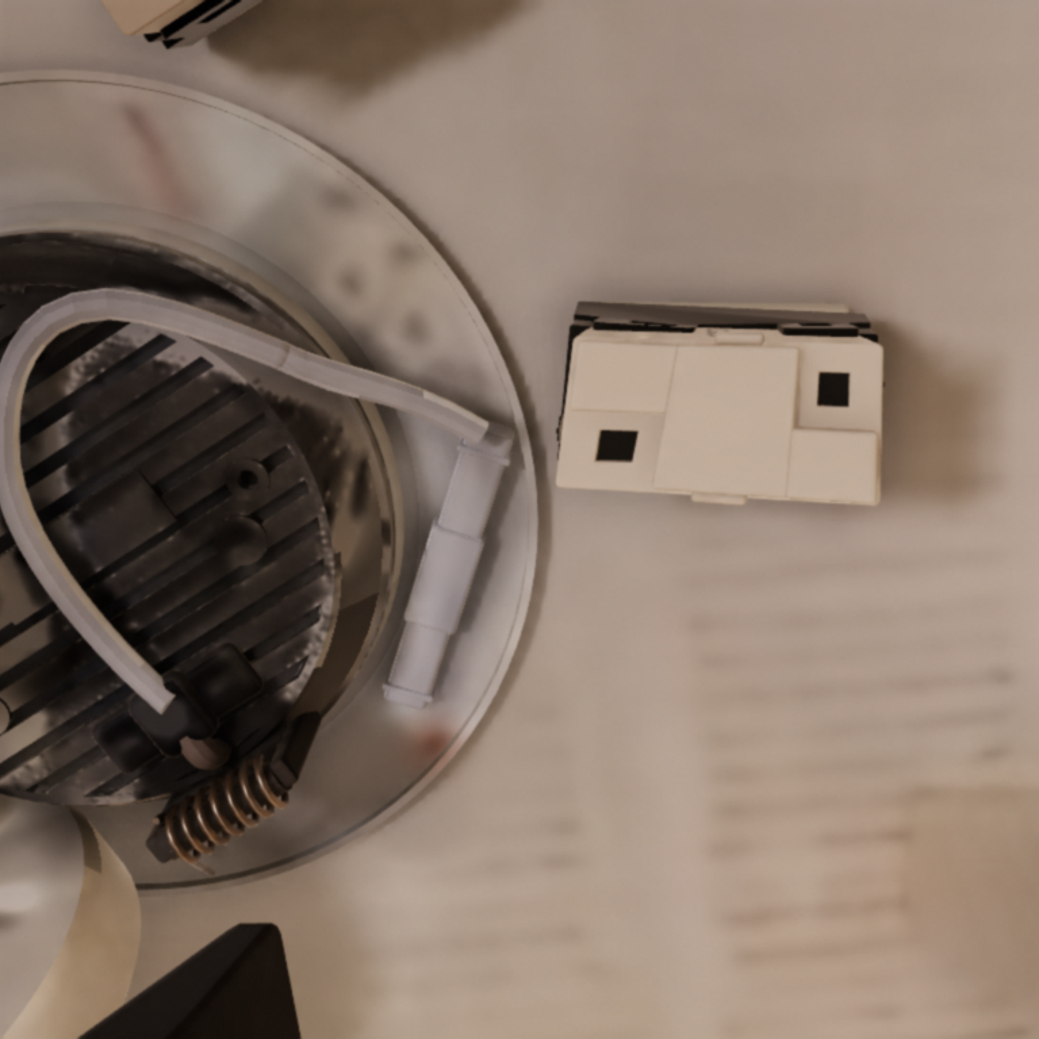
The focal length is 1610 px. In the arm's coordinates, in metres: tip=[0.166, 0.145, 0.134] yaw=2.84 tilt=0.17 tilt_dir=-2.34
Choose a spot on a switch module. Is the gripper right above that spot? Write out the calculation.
Switch module: pixel (794, 379)
Spot straight below the gripper: (693, 490)
Offset right in the picture: about 0.010 m
Offset up in the picture: about 0.024 m
Picture right, in the arm's axes = (cos(yaw), sin(yaw)) = (cos(2.84), sin(2.84)) = (-0.955, 0.297)
Picture up, in the arm's axes = (-sin(yaw), cos(yaw)) = (-0.297, -0.955)
Move = offset right * picture right + offset up * picture up = 0.010 * (-0.955, 0.297) + 0.024 * (-0.297, -0.955) = (-0.017, -0.020) m
Goal = tip + move = (0.166, 0.145) + (-0.017, -0.020) = (0.149, 0.125) m
Length of the move = sqrt((-0.017)^2 + (-0.020)^2) = 0.026 m
Lined up (within 0.02 m)? 0.026 >= 0.02, so no
